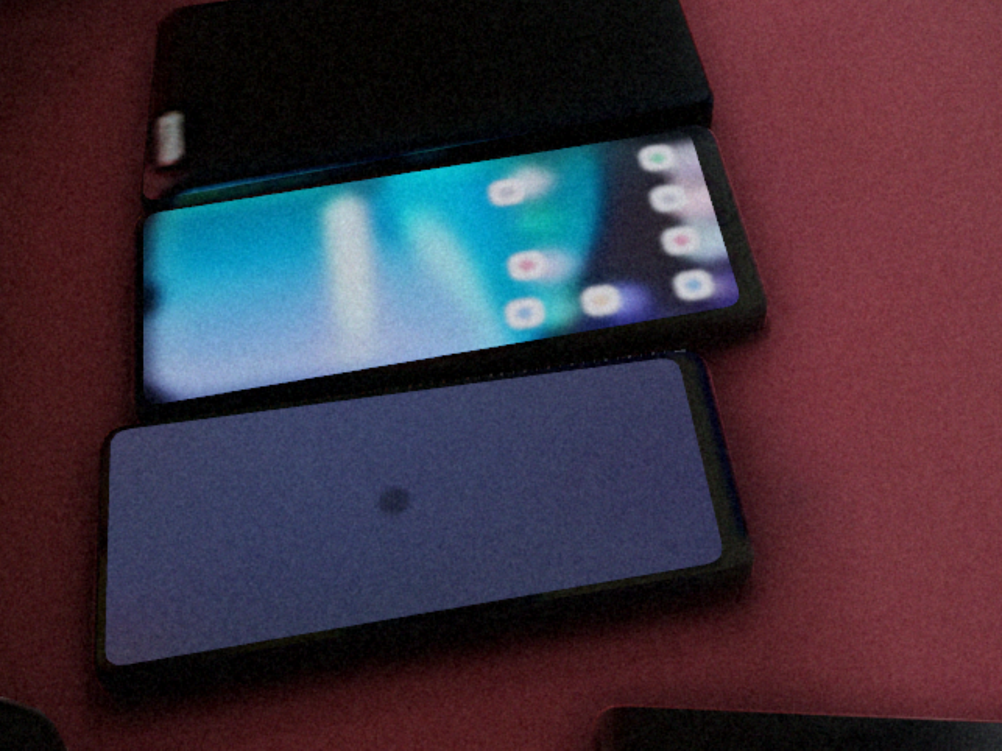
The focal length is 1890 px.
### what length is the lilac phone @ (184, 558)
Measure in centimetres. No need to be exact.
15 cm.

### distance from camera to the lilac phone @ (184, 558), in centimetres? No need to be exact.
45 cm.

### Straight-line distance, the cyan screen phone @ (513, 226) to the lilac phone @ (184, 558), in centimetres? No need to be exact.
13 cm.

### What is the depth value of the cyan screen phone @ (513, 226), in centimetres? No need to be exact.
51 cm.

